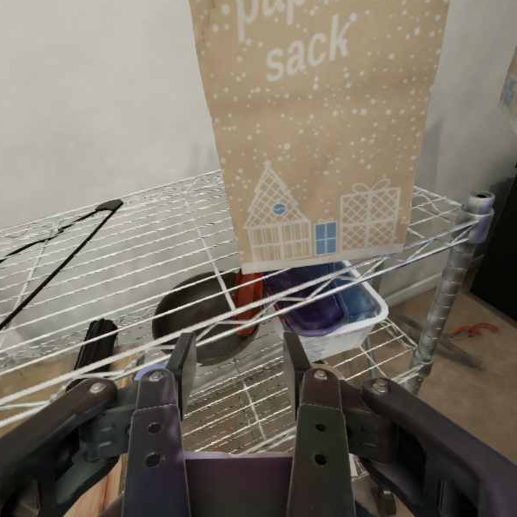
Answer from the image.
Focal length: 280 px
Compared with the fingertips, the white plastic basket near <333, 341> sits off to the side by 16.7 cm right.
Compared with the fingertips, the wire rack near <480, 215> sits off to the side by 28.7 cm right.
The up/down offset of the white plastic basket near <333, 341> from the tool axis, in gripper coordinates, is 15.5 cm down.
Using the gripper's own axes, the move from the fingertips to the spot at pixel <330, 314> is 15.2 cm right, 9.9 cm down and 31.0 cm forward.
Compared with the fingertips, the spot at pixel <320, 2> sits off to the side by 5.6 cm right.
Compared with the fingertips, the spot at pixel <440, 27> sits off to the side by 13.7 cm right.
